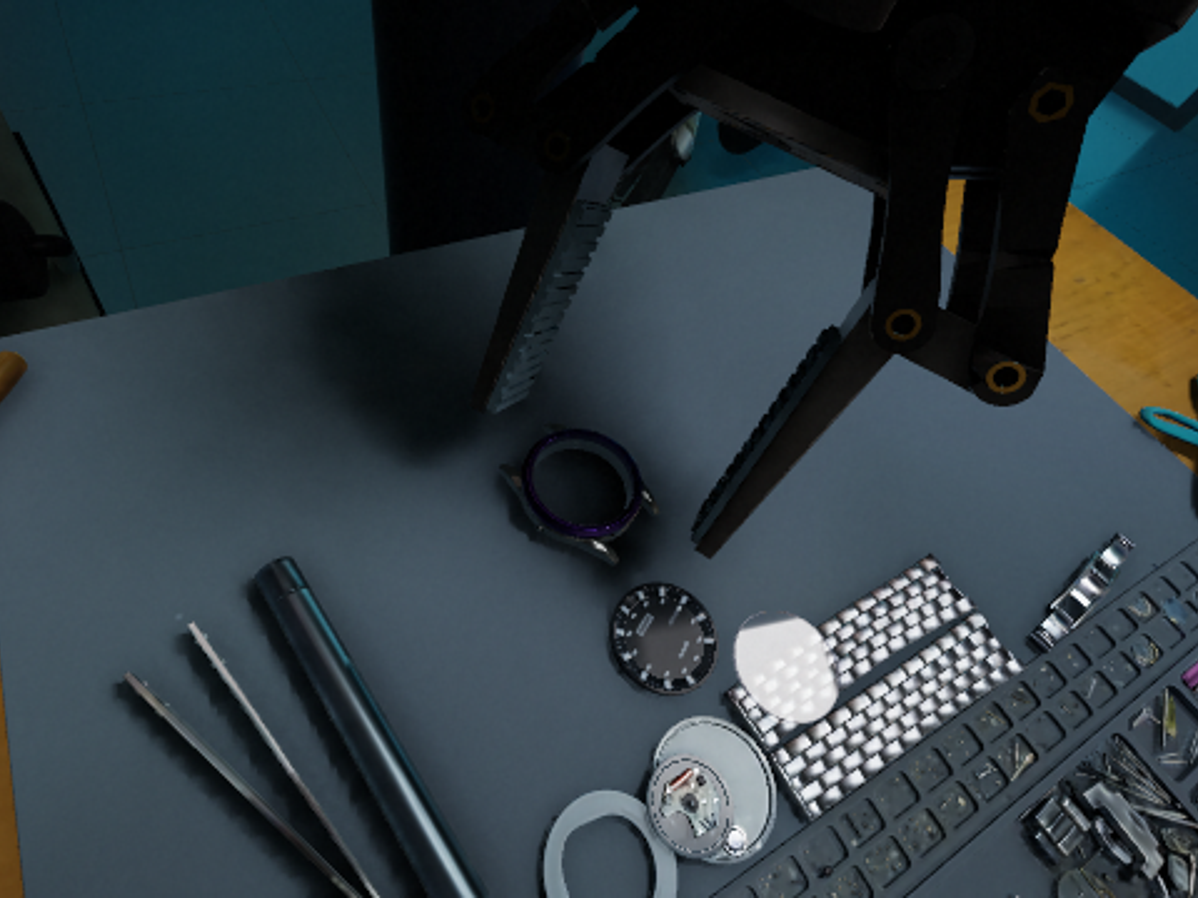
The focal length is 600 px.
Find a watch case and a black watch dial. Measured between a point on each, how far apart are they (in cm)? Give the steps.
Watch case: at (637, 490), depth ≈ 18.8 cm
Black watch dial: at (685, 652), depth ≈ 17.3 cm
Difference in the image plane ≈ 4.7 cm
Depth difference = 18.8 - 17.3 = 1.5 cm
Total distance = √(difference in the image plane² + depth difference²) = √(4.7² + 1.5²) = 4.9 cm
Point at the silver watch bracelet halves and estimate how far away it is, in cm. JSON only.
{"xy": [839, 752], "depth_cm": 16.3}
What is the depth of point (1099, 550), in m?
0.216
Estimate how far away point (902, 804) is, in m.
0.162
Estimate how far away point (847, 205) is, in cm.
30.9
